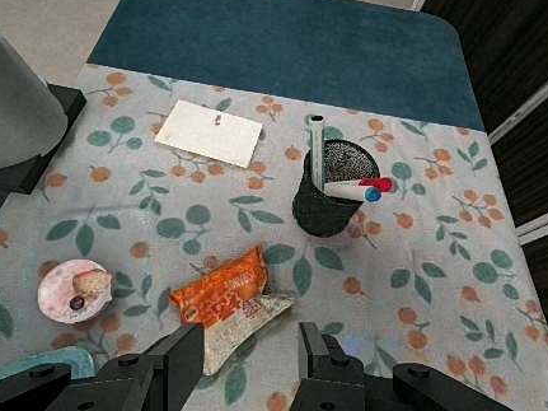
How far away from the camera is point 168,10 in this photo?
0.599 m

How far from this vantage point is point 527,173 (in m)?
0.840

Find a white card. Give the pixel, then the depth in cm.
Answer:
[238, 149], 44.7 cm

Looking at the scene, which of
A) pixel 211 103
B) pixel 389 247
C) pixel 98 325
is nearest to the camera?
pixel 98 325

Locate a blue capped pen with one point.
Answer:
(360,195)

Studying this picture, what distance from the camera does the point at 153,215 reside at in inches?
15.18

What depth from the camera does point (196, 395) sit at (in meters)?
0.291

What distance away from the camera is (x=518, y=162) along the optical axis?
0.916 m

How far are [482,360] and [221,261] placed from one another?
34.3 cm

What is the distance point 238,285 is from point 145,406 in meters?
0.256

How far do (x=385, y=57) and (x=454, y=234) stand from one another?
0.388 meters

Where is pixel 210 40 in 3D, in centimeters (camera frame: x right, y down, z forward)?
(-11.6, -30.3, 57.1)

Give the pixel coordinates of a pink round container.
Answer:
(89, 280)

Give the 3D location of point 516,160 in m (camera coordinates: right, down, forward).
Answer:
(0.783, -0.139, 0.930)

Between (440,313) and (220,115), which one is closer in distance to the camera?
(440,313)

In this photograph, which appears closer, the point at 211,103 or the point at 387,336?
the point at 387,336

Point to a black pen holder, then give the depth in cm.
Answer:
[335,216], 34.3 cm

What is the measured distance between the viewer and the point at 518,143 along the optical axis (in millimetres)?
980

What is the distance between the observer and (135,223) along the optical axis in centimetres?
37.8

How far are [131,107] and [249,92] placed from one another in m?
0.189

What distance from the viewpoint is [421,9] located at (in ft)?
2.668
